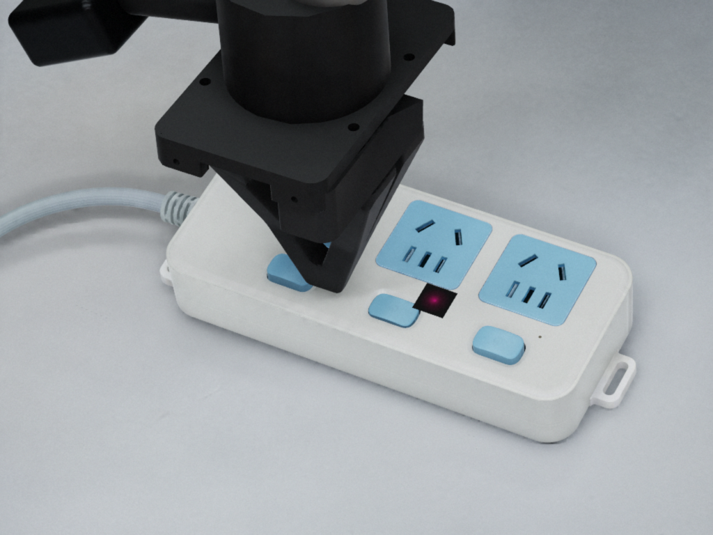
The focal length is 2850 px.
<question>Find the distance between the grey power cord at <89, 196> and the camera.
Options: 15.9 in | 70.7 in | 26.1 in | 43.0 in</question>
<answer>43.0 in</answer>
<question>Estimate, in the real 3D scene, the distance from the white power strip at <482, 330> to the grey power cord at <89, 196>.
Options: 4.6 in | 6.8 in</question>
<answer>6.8 in</answer>
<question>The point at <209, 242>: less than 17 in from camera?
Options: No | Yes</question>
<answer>No</answer>
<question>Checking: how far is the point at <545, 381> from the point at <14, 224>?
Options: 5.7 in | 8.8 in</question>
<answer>8.8 in</answer>
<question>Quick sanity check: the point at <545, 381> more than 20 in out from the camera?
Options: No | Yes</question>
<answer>Yes</answer>
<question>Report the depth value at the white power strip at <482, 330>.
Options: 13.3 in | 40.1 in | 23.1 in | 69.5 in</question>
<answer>40.1 in</answer>
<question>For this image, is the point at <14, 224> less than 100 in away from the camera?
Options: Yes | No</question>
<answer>Yes</answer>
